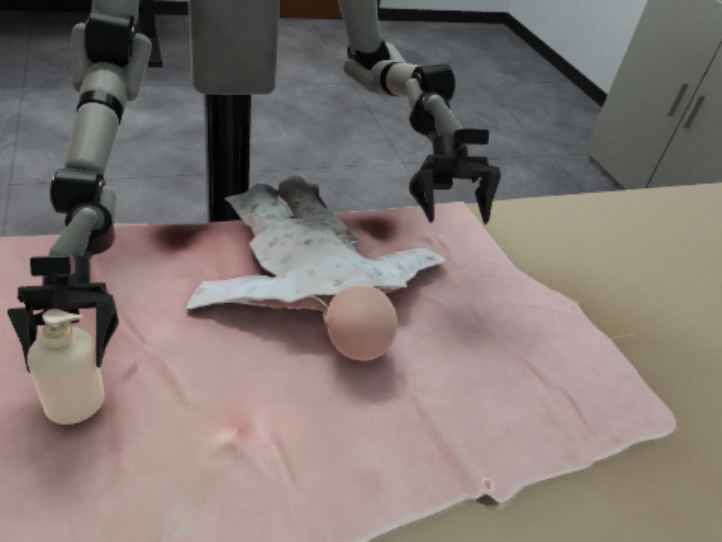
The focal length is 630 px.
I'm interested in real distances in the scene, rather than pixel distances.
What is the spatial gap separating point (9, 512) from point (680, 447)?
916 millimetres

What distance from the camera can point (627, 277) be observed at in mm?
1240

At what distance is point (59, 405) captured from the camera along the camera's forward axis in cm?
79.6

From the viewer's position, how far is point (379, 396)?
0.945 meters

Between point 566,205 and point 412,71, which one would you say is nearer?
point 412,71

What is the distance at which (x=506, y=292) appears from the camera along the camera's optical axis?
1.159m

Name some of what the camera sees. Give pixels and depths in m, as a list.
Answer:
- cream pump bottle [63, 368]: 0.757 m
- baby doll [367, 313]: 0.918 m

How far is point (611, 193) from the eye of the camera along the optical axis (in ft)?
4.840

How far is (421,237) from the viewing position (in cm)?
125.5

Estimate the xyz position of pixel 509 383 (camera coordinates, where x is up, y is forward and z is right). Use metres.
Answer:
(-0.178, 0.999, 0.236)

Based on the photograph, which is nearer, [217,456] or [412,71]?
[217,456]

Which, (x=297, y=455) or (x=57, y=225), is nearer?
(x=297, y=455)

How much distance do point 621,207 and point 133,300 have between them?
3.505 ft

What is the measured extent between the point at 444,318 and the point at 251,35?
670 millimetres

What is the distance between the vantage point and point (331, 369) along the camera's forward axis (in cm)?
97.2

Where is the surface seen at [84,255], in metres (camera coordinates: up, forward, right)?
(0.021, 0.864, -0.375)

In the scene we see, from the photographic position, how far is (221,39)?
1.235 meters

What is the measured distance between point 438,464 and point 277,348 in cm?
30.3
